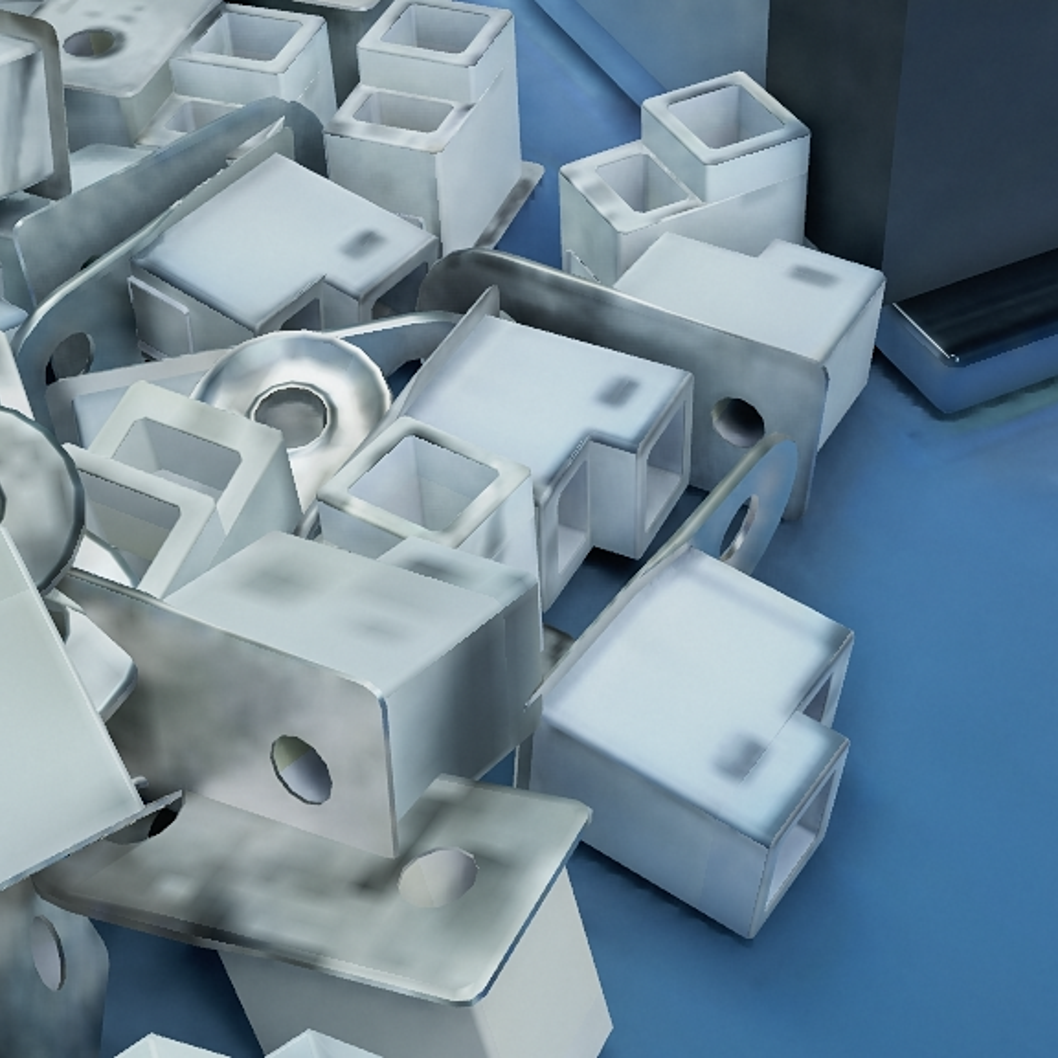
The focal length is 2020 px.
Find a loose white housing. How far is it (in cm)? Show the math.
Location: (741, 744)
Edge pixels: (619, 591), (848, 752)
Size in the image = √((848 - 619)² + (752 - 591)²) = 280 px
True size ≈ 2.4 cm
Distance = focal length × true size / size in the image = 2020 × 2.4 / 280 = 17.3 cm
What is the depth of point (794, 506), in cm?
20.4
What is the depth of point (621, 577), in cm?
20.2
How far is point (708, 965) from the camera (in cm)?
16.8
